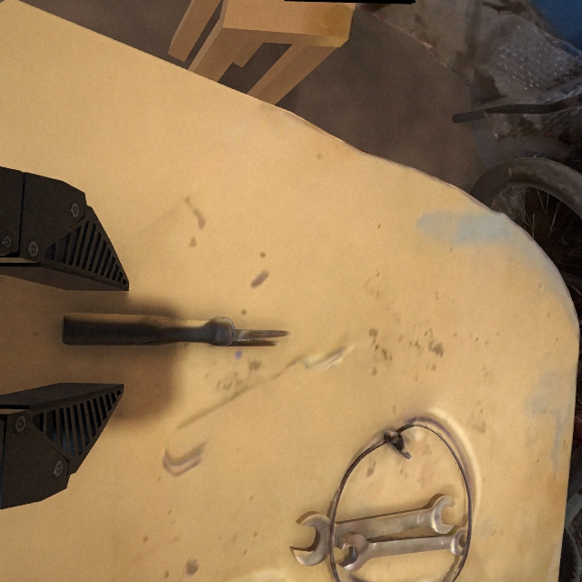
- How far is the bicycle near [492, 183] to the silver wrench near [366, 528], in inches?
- They're about 41.9 inches apart.
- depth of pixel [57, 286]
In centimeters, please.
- It's 19.0 centimeters away.
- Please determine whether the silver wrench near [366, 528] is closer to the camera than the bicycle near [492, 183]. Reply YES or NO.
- YES
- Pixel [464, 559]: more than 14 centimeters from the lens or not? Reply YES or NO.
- YES
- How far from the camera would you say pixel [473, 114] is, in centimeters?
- 131.9 centimeters from the camera.
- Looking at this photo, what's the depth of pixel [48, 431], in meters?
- Approximately 0.144 meters.
